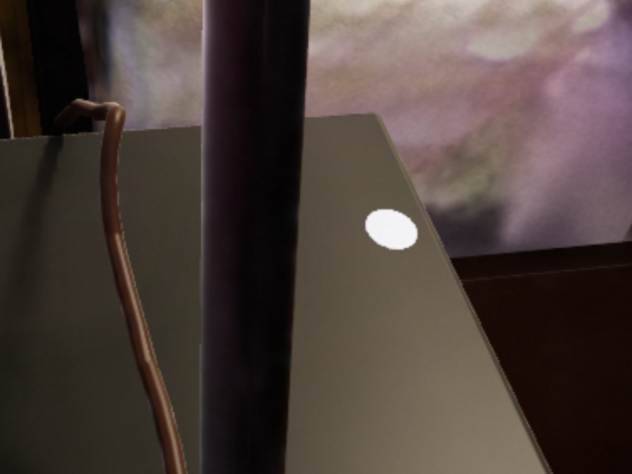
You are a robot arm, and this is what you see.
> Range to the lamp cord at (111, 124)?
34.8 centimeters
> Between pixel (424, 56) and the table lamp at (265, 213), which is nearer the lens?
The table lamp at (265, 213)
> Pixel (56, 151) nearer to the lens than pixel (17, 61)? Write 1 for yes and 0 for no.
1
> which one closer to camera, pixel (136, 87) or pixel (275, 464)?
Pixel (275, 464)
